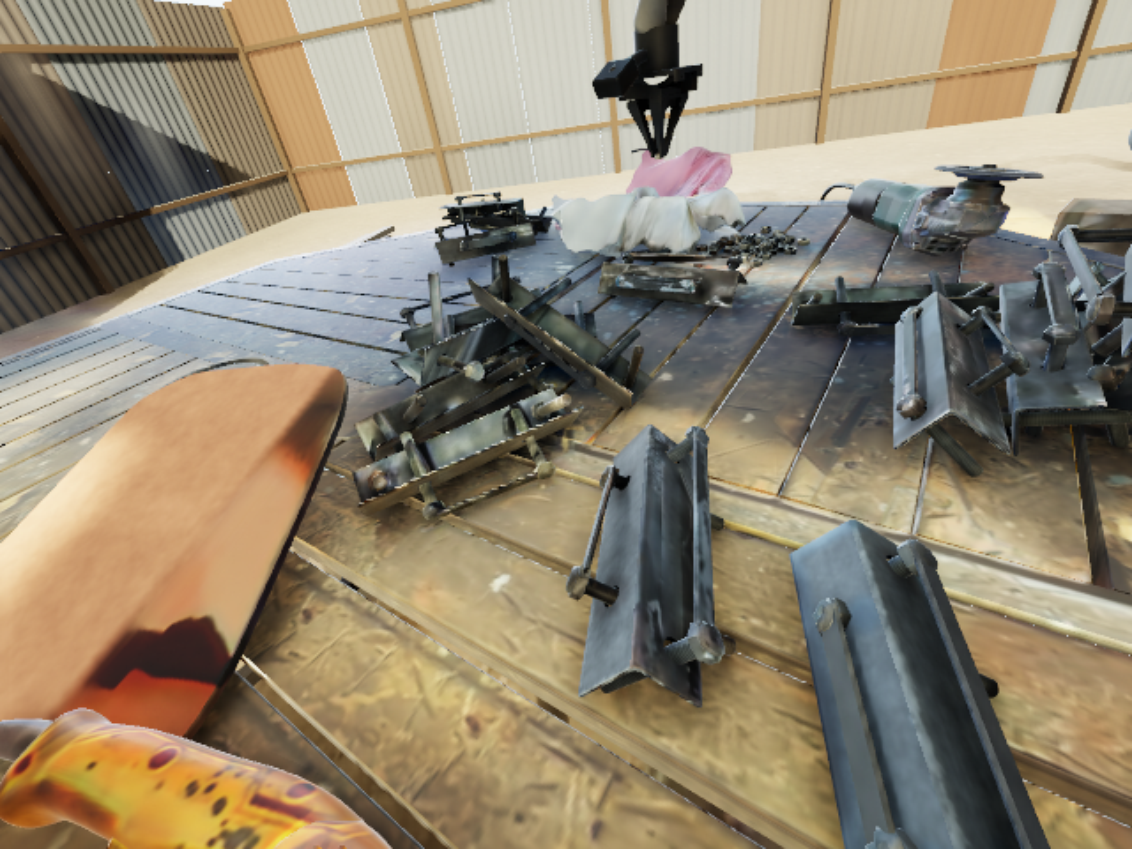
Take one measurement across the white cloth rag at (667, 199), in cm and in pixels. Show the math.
Real size ≈ 24.4 cm
Endpoints: (553, 208), (735, 195)
Apparent size = √((735 - 553)² + (208 - 195)²) = 182 px
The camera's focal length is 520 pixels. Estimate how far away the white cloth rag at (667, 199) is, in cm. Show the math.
Depth = focal length × real size / apparent size = 520 × 24.4 / 182 = 69.7 cm
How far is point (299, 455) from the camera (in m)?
0.30
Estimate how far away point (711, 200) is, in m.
0.65
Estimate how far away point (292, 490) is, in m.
0.29
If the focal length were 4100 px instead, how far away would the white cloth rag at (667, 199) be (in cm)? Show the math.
Depth = focal length × real size / apparent size = 4100 × 24.4 / 182 = 549.7 cm
